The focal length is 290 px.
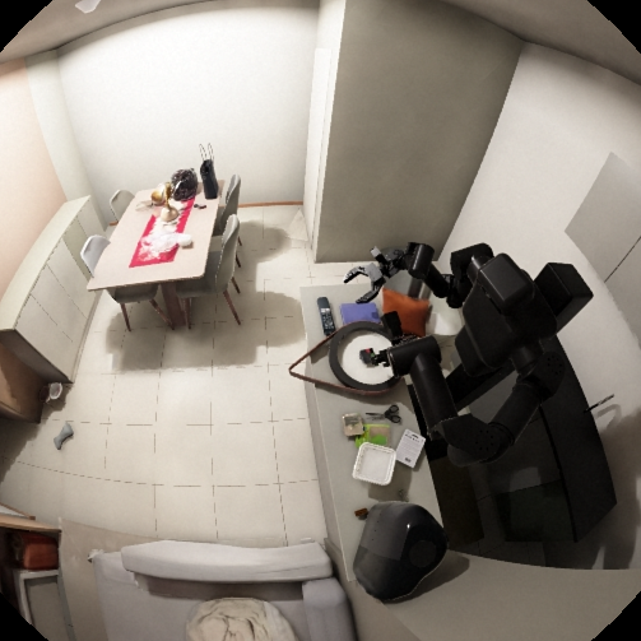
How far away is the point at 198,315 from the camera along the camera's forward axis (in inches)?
93.80

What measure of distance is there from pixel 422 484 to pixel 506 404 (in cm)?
44.6

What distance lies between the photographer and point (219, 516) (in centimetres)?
148.3

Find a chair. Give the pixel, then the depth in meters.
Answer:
[126, 295], 1.837 meters

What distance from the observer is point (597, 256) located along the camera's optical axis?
973 millimetres

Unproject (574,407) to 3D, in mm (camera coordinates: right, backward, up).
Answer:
(1567, -1236, -531)

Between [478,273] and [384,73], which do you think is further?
[384,73]

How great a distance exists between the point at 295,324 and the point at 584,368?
225.4 centimetres

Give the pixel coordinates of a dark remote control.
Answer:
(325, 312)

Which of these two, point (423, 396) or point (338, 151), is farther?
point (338, 151)

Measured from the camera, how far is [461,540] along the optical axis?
4.741ft

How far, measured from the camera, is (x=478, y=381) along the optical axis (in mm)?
1084

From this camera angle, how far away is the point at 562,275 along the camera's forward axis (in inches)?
25.92

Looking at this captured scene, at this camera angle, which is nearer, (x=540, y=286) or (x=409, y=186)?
(x=540, y=286)

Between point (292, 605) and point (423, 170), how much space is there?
3.077 meters

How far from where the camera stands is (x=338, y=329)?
1.118 metres

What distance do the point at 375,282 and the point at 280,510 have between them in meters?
1.520

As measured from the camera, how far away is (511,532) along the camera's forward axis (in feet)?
4.224

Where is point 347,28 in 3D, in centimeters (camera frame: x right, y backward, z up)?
(17.0, -114.6, 184.2)

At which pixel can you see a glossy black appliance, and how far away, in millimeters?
(388, 556), 480 millimeters
